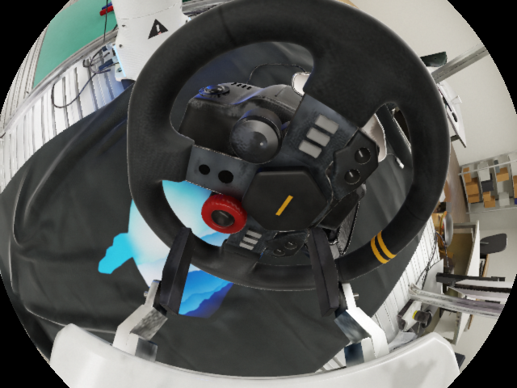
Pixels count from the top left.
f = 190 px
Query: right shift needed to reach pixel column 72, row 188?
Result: no
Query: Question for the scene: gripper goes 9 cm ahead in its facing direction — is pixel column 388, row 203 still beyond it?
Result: yes
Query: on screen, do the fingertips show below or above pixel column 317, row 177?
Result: below
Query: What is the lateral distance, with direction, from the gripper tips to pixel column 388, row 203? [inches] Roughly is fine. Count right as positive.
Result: 13
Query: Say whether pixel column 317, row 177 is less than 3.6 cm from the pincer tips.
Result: no
